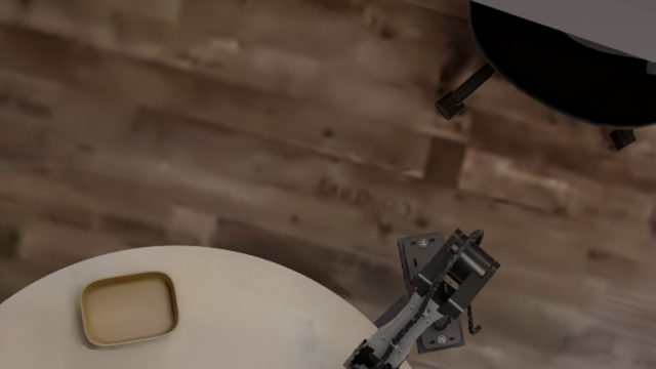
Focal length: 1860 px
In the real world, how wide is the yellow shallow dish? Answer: Edge to edge, the yellow shallow dish spans 0.17 m.
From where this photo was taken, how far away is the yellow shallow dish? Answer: Seen from the camera, the yellow shallow dish lies at a depth of 3.29 m.
